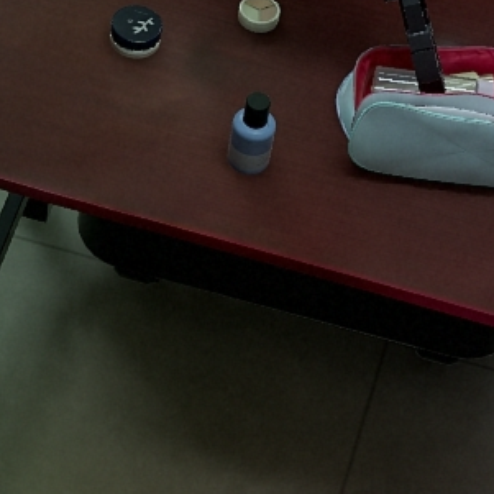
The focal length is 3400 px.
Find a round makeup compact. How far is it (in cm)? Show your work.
Location: (260, 15)
Opposite edges: (239, 9), (278, 17)
Size in the image = √((278 - 239)² + (17 - 9)²) = 40 px
True size ≈ 4.4 cm
Depth = focal length · true size / size in the image = 3400 · 4.4 / 40 = 374.0 cm
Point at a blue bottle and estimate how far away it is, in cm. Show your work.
Location: (248, 158)
Opposite edges: (229, 138), (272, 146)
Size in the image = √((272 - 229)² + (146 - 138)²) = 44 px
True size ≈ 4.5 cm
Depth = focal length · true size / size in the image = 3400 · 4.5 / 44 = 347.7 cm
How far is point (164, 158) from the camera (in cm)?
359.7
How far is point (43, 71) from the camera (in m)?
3.65
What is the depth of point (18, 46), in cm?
366.7
